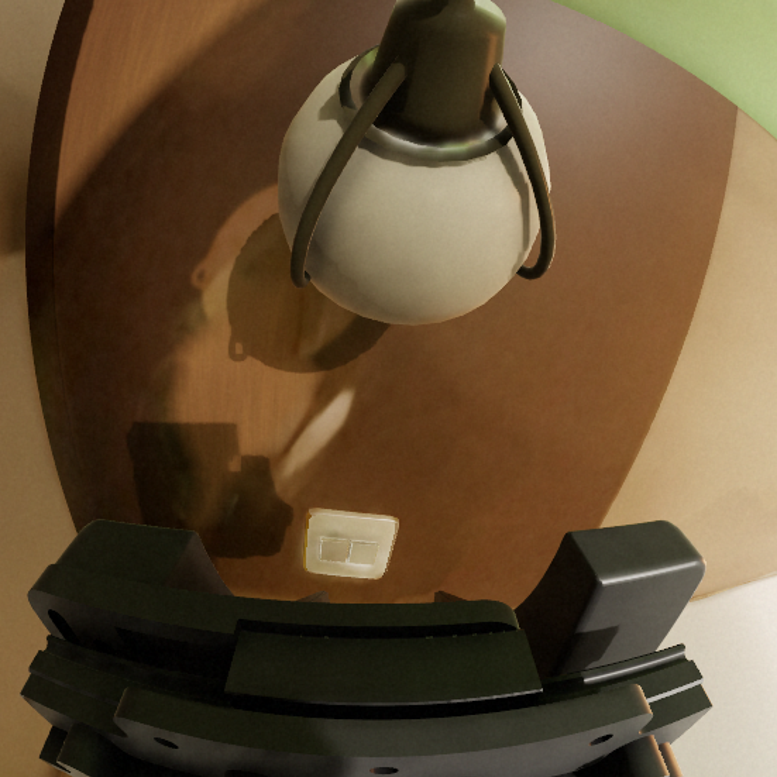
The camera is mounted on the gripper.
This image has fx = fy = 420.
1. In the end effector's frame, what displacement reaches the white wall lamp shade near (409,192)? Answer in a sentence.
The arm brings its fingertips to the white wall lamp shade near (409,192) by translating the gripper 1.0 cm right, 14.1 cm up and 1.0 cm forward.
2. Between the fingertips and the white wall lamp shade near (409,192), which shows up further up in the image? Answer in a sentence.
In the image, the white wall lamp shade near (409,192) appears further up.
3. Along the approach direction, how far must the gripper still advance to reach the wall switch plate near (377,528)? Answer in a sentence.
Along the tool axis, the wall switch plate near (377,528) sits beyond the tool tip by 18.8 cm.
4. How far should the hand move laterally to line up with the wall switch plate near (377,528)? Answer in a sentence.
The lateral move that lines the hand up with the wall switch plate near (377,528) is 0.6 cm left.
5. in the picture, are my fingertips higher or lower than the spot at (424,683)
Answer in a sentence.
The fingertips are higher in the picture.
